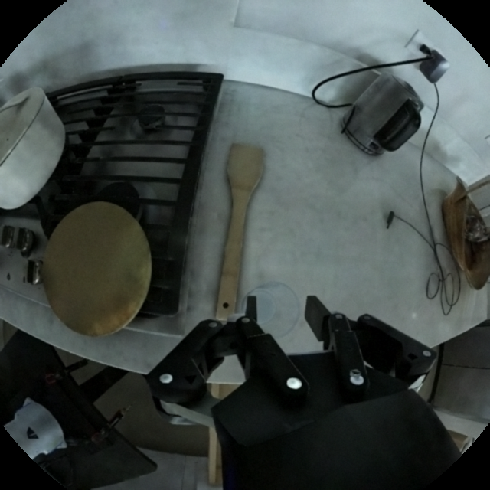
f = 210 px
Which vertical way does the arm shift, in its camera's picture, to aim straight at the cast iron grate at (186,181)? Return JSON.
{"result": "up"}
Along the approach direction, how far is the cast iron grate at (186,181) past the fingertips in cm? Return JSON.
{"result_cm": 12.8}
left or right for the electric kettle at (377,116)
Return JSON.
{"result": "right"}
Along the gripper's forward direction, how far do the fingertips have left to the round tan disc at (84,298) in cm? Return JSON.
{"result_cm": 3.1}
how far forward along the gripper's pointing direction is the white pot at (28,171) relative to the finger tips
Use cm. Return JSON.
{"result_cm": 3.6}
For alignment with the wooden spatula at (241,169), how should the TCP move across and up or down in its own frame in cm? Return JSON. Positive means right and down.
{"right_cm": -3.6, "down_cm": -14.2}
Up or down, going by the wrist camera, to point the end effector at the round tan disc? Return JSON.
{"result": "down"}
